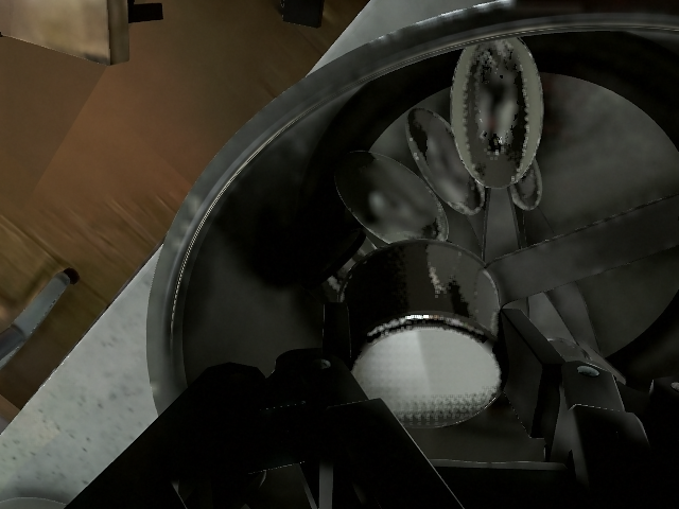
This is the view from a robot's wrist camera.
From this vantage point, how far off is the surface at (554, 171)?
0.18 metres
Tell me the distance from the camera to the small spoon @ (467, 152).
0.17 metres
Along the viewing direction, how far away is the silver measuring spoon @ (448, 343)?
0.14 metres
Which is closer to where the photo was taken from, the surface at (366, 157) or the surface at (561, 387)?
The surface at (561, 387)
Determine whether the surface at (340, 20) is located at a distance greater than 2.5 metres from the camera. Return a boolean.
False
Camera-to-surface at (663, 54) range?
0.15 metres
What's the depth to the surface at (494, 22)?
0.07 metres
